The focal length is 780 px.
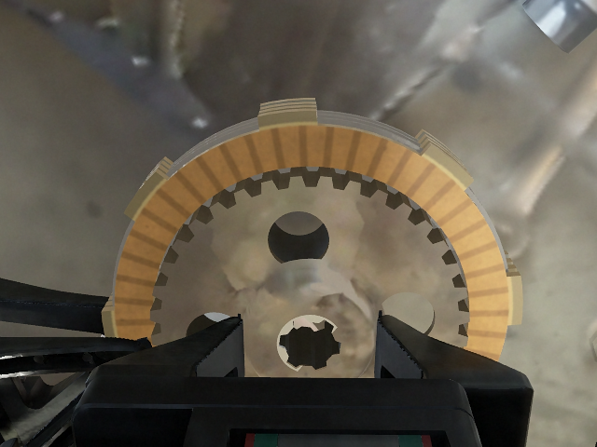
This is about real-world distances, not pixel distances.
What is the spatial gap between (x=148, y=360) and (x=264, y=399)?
1.16 inches

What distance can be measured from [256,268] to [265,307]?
12 millimetres

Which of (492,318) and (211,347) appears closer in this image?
(211,347)

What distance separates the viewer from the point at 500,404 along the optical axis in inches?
5.49

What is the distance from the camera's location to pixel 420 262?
212mm

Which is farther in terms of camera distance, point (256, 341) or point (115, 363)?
point (256, 341)

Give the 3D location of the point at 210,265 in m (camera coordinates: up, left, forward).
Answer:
(-0.012, 0.024, 0.213)

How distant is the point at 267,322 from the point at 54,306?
81mm

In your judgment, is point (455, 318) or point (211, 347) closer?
point (211, 347)

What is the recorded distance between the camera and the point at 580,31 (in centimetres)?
26.1

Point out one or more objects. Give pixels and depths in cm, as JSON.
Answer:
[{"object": "yellow friction plate", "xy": [412, 172], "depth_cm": 21.1}, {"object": "grey steel plate", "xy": [420, 149], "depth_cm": 21.2}]

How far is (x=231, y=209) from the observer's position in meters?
0.21

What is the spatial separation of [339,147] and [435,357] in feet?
0.24

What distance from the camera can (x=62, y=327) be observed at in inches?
9.97

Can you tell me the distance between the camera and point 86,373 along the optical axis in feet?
0.85

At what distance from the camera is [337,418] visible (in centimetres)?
12.6

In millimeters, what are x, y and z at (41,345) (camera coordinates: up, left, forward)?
(-35, 74, 225)

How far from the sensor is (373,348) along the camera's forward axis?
213 mm
